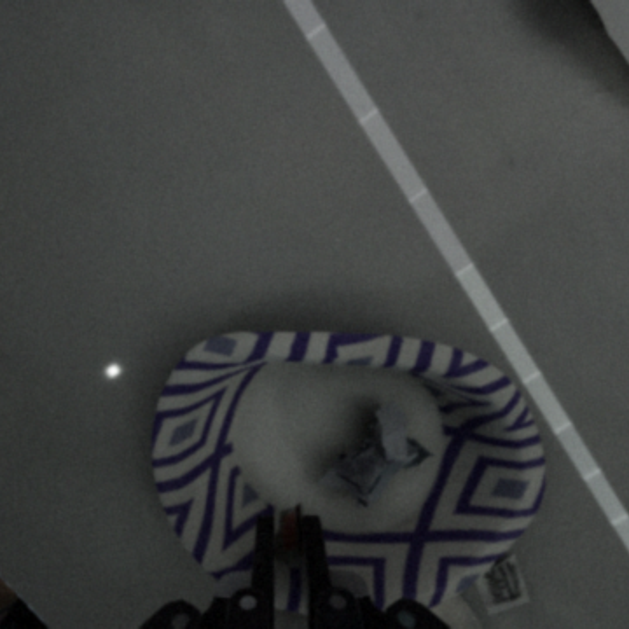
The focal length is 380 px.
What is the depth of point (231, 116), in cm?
16.6
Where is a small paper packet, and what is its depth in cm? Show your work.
Position in the image: (493, 584)
Edge pixels: (478, 593), (522, 577)
Size in pixels = √((522 - 478)² + (593 - 577)²) = 47 px
Physical size ≈ 2.4 cm
Depth = focal length × physical size / size in pixels = 380 × 2.4 / 47 = 19.4 cm
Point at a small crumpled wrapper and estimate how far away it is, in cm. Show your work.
Position in the image: (376, 463)
Edge pixels: (337, 488), (406, 432)
Size in pixels = √((406 - 337)² + (488 - 432)²) = 89 px
Physical size ≈ 4.2 cm
Depth = focal length × physical size / size in pixels = 380 × 4.2 / 89 = 17.9 cm
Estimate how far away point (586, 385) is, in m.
0.187
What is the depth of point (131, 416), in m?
0.188
